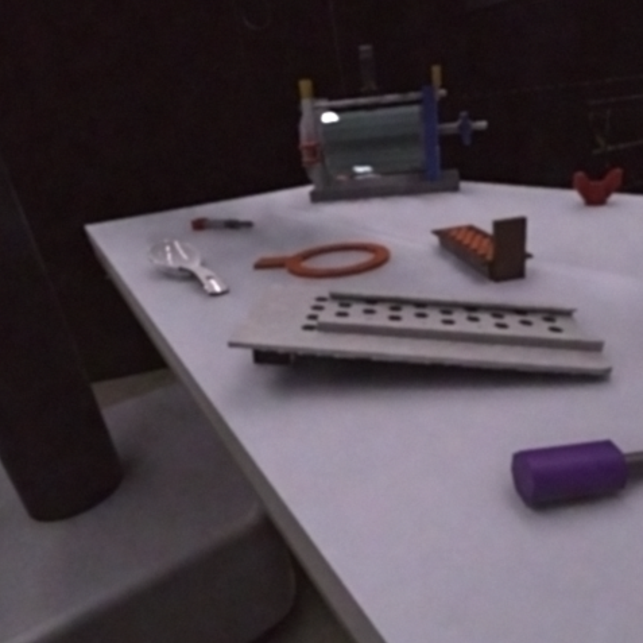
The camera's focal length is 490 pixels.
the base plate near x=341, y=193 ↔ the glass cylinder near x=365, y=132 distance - 8.7 cm
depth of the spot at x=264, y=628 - 70.5 cm
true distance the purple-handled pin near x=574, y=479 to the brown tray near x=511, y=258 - 20.8 cm
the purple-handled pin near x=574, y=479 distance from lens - 13.3 cm
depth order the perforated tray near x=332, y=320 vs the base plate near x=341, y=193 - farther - the base plate
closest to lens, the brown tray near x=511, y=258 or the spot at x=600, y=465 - the spot at x=600, y=465
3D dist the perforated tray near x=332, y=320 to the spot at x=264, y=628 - 66.2 cm
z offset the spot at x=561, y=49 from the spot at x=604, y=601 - 123.9 cm
